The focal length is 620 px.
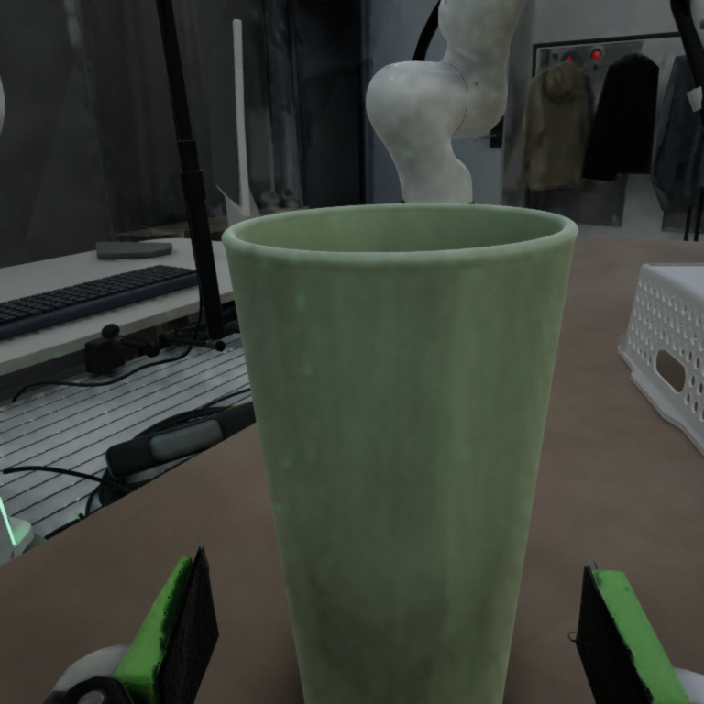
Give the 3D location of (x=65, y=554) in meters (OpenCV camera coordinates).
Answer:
(-0.134, 0.094, 0.292)

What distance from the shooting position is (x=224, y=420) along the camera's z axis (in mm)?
644

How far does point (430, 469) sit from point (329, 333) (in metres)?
0.039

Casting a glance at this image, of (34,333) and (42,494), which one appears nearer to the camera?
(42,494)

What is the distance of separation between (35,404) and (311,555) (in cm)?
77.5

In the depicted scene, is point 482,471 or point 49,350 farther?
point 49,350

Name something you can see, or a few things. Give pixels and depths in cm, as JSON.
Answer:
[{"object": "white plastic basket", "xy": [680, 292], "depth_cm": 41.6}, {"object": "keyboard", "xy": [59, 310], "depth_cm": 95.7}, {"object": "light green cup", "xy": [450, 433], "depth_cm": 13.6}]

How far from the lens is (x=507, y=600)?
0.170 m

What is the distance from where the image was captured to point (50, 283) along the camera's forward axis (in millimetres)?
1228

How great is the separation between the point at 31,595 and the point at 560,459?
0.903ft

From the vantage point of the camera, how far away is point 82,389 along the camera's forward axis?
866 millimetres

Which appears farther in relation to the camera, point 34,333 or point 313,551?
point 34,333

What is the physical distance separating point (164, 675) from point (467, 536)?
0.073 metres

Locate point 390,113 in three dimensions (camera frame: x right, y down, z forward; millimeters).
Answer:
(54, -333, 872)

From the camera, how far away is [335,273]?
0.123 metres

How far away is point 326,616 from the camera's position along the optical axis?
16.5 centimetres

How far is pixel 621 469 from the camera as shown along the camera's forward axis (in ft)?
1.134

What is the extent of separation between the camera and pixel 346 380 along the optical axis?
5.21 inches
